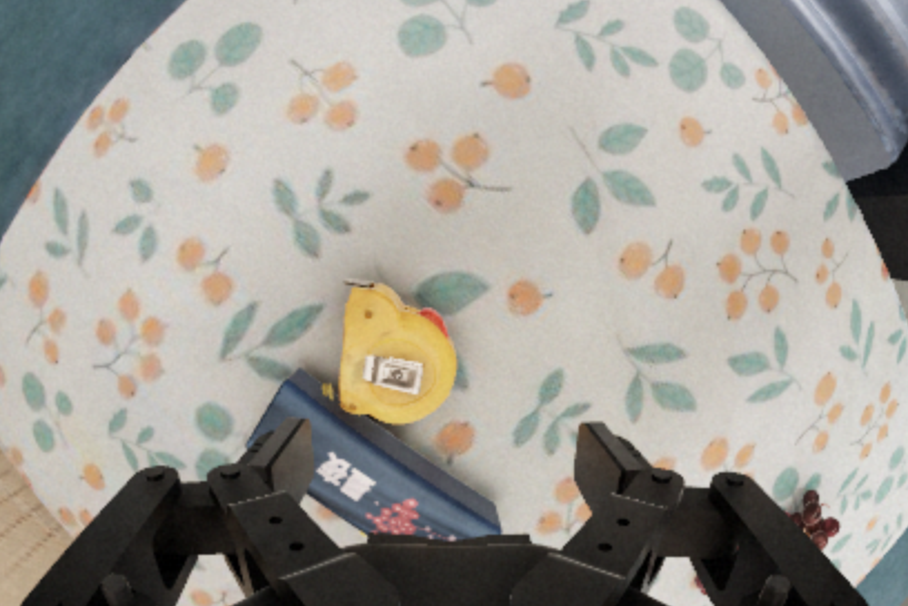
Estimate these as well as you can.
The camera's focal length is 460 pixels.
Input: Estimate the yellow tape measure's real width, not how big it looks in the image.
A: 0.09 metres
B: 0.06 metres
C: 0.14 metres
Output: B: 0.06 metres
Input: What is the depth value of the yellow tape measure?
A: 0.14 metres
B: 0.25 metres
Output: B: 0.25 metres
